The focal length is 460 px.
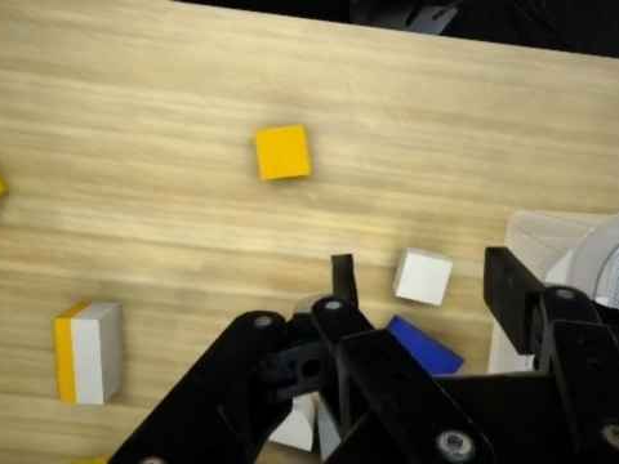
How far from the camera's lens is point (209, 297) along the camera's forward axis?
352 mm

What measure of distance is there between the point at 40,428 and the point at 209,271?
19.3cm

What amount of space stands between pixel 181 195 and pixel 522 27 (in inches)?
41.87

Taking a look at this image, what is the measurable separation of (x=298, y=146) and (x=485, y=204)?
140mm

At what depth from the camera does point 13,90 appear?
1.075ft

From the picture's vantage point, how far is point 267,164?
304mm

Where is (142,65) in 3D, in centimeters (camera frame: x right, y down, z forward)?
(-11.1, -11.2, 31.9)

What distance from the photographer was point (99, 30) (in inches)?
12.44

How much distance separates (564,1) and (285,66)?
1.06 meters

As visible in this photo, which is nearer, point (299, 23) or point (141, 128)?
point (299, 23)

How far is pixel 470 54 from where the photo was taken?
0.30 metres

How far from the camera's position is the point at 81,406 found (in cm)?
37.7

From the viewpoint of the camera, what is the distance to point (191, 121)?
325 mm

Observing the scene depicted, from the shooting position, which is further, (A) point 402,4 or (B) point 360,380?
(A) point 402,4

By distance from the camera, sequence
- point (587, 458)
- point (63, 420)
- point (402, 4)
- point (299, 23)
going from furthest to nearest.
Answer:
point (402, 4)
point (63, 420)
point (299, 23)
point (587, 458)

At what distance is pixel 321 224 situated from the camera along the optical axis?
0.34 meters

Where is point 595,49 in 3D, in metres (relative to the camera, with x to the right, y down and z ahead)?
(0.692, -0.442, 1.080)
